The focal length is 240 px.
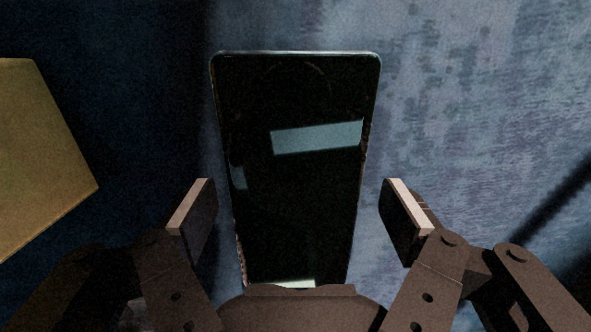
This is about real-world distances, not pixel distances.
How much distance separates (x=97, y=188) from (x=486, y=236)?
0.253m

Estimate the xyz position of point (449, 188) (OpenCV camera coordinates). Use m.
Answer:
(0.094, 0.014, 0.148)

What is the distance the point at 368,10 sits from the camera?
0.103 m

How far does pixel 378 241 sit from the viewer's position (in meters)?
0.170

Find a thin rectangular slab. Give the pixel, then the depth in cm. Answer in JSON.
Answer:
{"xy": [307, 147], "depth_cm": 12.4}

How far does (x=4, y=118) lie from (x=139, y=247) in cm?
8.2

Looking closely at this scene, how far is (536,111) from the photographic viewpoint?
12.5 cm

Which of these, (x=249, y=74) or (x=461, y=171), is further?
(x=461, y=171)

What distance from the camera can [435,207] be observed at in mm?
155

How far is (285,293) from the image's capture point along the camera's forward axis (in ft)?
0.222

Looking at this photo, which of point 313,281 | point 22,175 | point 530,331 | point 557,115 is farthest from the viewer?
point 313,281

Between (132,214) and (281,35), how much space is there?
141 millimetres

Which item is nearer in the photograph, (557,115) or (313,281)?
(557,115)

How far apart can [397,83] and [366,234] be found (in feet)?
0.328

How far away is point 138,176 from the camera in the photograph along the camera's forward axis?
0.466 ft

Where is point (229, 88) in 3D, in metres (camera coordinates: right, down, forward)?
(-0.030, -0.035, 0.110)

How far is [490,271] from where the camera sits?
7.7 centimetres

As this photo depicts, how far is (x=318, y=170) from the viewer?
0.131 m
